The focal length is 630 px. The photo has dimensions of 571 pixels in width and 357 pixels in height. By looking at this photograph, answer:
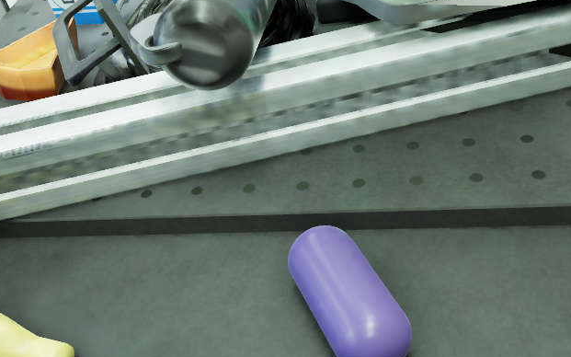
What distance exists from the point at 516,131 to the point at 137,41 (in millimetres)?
176

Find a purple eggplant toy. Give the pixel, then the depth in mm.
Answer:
(358,318), 211 mm

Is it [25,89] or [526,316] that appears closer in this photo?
[526,316]

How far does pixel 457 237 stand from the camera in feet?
0.880

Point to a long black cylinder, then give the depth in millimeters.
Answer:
[200,18], 247 millimeters

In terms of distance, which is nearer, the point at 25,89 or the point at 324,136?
the point at 324,136

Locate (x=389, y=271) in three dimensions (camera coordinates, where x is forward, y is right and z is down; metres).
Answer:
(0.261, 0.043, 0.039)

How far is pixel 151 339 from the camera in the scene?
256mm

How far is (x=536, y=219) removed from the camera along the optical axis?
0.262 meters

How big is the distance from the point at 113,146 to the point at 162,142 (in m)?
0.026

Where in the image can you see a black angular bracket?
(67, 51)

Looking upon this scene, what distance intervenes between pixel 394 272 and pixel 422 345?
0.037 m

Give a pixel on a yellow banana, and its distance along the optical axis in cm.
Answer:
(4,341), 24.1 cm

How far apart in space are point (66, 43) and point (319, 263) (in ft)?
0.764

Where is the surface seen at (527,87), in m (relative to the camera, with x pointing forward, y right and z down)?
(0.306, 0.118, -0.044)

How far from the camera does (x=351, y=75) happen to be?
28.6cm

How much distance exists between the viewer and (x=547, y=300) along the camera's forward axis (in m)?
0.237

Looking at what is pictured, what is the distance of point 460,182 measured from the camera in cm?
27.5

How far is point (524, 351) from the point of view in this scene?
0.222m

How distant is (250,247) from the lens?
0.286m

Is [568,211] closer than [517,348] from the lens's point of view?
No
